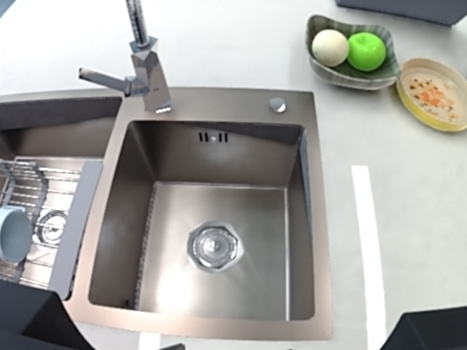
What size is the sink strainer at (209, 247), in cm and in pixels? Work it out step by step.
Real size ≈ 8.3 cm
Endpoints: (193, 247), (235, 247)
Apparent size = 235 - 193 = 42 px
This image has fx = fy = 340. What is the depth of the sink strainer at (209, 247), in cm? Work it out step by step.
Distance from the camera = focal length × real size / apparent size = 340 × 8.3 / 42 = 67.2 cm
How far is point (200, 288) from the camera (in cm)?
60.3
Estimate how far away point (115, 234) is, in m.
0.501
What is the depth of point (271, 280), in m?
0.614
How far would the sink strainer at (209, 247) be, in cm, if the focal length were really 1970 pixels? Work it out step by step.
Distance from the camera = focal length × real size / apparent size = 1970 × 8.3 / 42 = 389.3 cm
